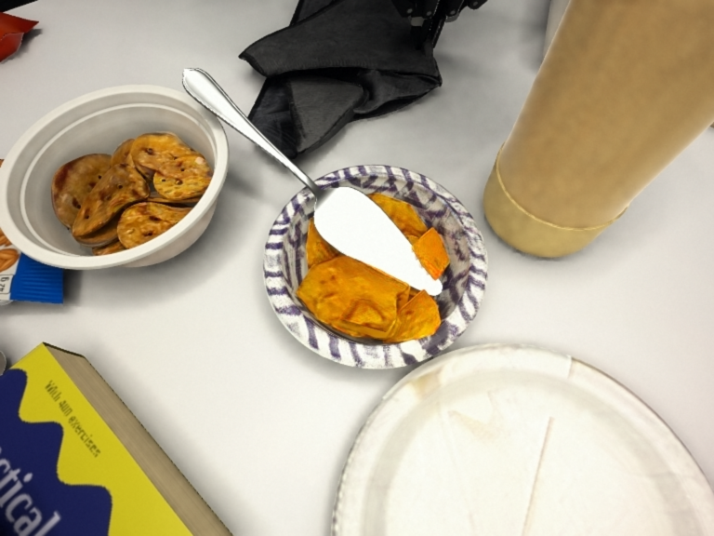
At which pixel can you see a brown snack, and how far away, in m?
(130, 176), 0.304 m

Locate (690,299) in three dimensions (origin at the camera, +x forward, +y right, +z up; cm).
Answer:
(29.9, 24.3, -2.3)

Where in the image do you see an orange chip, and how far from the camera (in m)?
(337, 278), 0.280 m

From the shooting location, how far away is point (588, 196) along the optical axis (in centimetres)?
24.0

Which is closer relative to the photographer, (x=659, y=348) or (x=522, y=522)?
(x=522, y=522)

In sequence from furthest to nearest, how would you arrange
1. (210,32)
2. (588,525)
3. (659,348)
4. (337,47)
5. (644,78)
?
(210,32)
(337,47)
(659,348)
(588,525)
(644,78)

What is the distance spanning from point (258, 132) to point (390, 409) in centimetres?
20.5

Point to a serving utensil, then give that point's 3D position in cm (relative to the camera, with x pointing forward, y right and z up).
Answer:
[387,250], at (29.5, 2.2, 1.2)

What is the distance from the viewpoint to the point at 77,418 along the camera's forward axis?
22.3 cm

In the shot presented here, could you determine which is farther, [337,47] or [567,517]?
[337,47]

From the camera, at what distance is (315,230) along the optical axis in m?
0.30

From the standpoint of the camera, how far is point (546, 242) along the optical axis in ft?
0.95

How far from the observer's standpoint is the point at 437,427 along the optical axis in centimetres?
26.1

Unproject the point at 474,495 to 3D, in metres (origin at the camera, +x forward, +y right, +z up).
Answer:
(0.245, 0.070, -0.136)

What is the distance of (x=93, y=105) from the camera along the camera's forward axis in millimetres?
310

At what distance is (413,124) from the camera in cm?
37.3

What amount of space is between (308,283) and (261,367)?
0.07 metres

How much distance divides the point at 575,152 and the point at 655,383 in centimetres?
17.1

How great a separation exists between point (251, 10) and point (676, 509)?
1.821 feet

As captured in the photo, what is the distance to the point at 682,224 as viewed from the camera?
32.5cm
